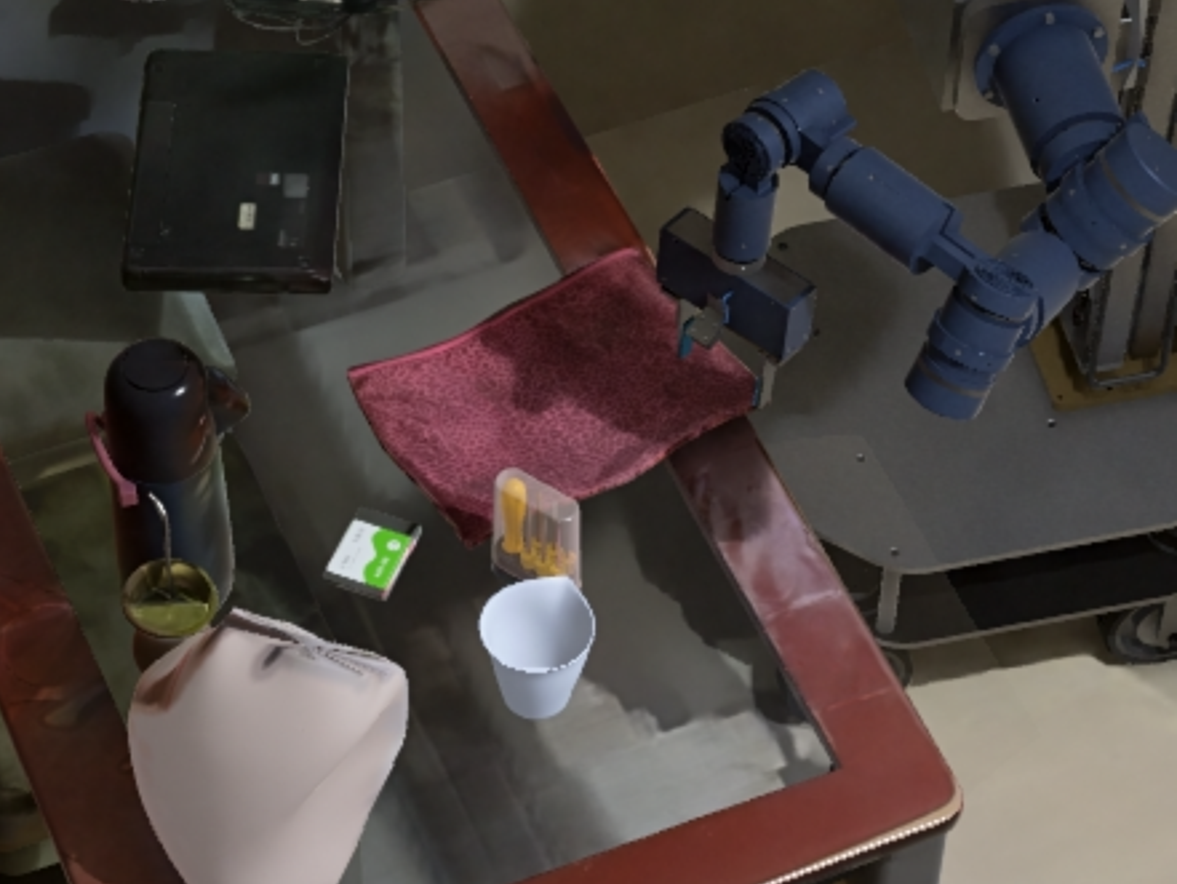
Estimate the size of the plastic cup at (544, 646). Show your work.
True size ≈ 12.8 cm
Opposite edges: (521, 582), (565, 704)
Apparent size = √((565 − 521)² + (704 − 582)²) = 130 px
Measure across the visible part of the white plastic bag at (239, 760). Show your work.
True size ≈ 24.9 cm
Opposite edges: (128, 711), (367, 818)
Apparent size = √((367 − 128)² + (818 − 711)²) = 262 px
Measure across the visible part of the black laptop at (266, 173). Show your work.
True size ≈ 19.0 cm
Opposite edges: (168, 166), (341, 179)
Apparent size = √((341 − 168)² + (179 − 166)²) = 173 px
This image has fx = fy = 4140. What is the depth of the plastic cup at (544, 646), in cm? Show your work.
Distance = focal length × true size / apparent size = 4140 × 12.8 / 130 = 407.6 cm
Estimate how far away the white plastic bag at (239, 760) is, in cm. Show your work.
Distance = focal length × true size / apparent size = 4140 × 24.9 / 262 = 393.5 cm
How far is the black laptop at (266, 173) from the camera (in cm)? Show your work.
Distance = focal length × true size / apparent size = 4140 × 19.0 / 173 = 454.7 cm
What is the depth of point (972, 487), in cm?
474.2
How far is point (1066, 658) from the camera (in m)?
5.077
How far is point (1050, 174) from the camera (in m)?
4.051
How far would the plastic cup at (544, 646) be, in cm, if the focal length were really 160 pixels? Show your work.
Distance = focal length × true size / apparent size = 160 × 12.8 / 130 = 15.8 cm
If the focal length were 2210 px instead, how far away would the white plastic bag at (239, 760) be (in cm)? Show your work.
Distance = focal length × true size / apparent size = 2210 × 24.9 / 262 = 210.0 cm
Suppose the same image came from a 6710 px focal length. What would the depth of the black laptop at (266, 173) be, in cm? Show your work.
Distance = focal length × true size / apparent size = 6710 × 19.0 / 173 = 736.9 cm
